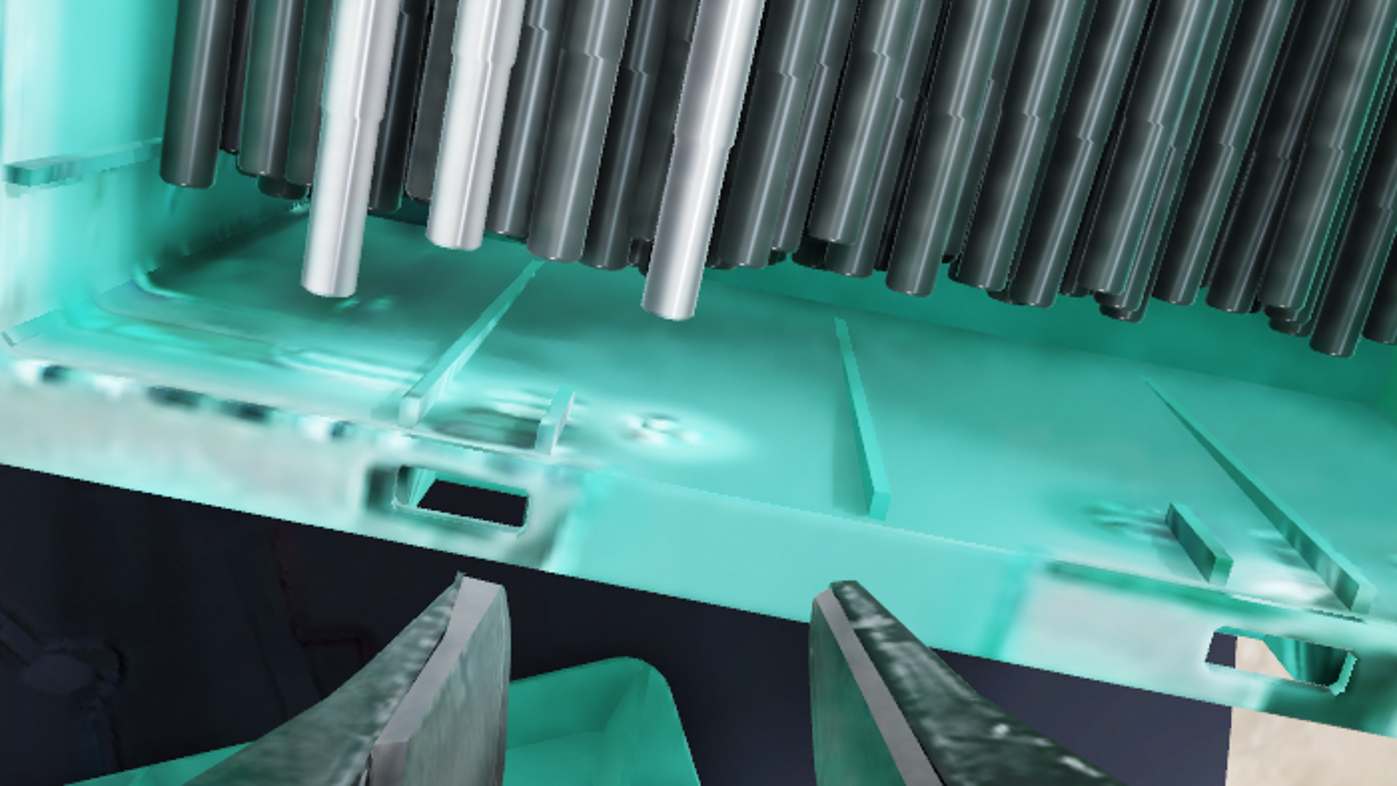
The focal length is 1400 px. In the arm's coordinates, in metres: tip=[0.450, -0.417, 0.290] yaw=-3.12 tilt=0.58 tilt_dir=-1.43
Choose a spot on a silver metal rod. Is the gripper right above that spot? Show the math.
Silver metal rod: pixel (475, 28)
Spot straight below the gripper: (718, 248)
Gap right in the image ≈ -0.035 m
Gap up in the image ≈ 0.054 m
Image right, in the arm's axes = (cos(yaw), sin(yaw)) = (cos(-3.12), sin(-3.12)) = (-1.000, -0.022)
Image up, in the arm's axes = (-sin(yaw), cos(yaw)) = (0.022, -1.000)
Move = gap right × image right + gap up × image up = -0.035 × (-1.000, -0.022) + 0.054 × (0.022, -1.000) = (0.036, -0.053) m
New position = tip + move = (0.450, -0.417) + (0.036, -0.053) = (0.486, -0.470) m
Distance to move = √(0.036² + (-0.053)²) = 0.064 m
Lined up (within 0.02 m)? 0.064 ≥ 0.02, so no
